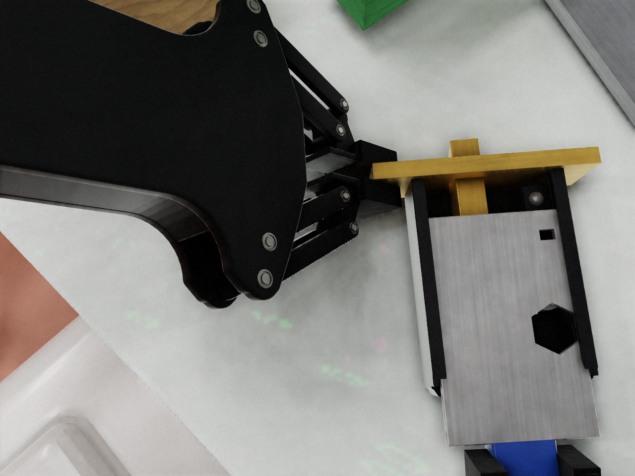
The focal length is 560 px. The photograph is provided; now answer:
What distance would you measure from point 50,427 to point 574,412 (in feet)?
1.982

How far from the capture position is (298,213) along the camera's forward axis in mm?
158

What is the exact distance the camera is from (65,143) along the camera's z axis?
115mm

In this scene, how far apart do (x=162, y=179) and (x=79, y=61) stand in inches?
1.20

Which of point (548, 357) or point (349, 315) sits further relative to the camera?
point (349, 315)

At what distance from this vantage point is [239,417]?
0.196 m

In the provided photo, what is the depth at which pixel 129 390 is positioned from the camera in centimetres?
63.4

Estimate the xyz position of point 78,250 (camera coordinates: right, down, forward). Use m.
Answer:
(-0.091, 0.005, 0.213)

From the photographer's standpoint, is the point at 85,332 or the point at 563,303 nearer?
the point at 563,303

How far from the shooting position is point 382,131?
221 mm

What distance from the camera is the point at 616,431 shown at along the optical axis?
0.191 metres

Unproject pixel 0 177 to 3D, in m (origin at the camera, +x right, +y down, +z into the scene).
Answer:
(-0.065, -0.012, 0.114)

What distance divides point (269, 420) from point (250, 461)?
1.5 centimetres

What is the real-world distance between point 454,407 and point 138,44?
13.8 cm

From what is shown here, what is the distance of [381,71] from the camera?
0.747ft

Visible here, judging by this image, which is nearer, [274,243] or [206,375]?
[274,243]

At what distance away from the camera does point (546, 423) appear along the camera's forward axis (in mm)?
174
